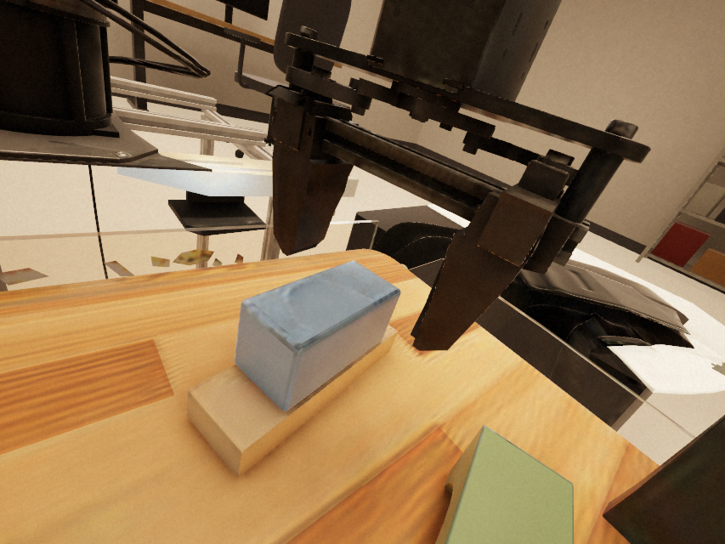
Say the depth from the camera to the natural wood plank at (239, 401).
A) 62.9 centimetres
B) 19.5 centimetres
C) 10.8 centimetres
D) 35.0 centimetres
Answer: C)
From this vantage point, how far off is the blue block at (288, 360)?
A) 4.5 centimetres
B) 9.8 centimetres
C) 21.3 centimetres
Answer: B)
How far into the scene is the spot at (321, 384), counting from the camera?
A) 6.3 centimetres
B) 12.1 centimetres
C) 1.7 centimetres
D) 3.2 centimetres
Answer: B)
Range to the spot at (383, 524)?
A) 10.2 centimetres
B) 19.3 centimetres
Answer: A)
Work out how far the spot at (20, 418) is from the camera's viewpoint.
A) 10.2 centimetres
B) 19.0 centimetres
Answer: A)
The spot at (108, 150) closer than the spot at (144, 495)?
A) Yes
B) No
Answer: B)
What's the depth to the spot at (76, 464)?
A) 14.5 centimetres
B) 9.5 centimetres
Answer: B)
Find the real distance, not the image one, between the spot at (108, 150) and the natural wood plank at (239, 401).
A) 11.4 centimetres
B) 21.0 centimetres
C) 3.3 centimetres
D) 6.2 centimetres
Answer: B)
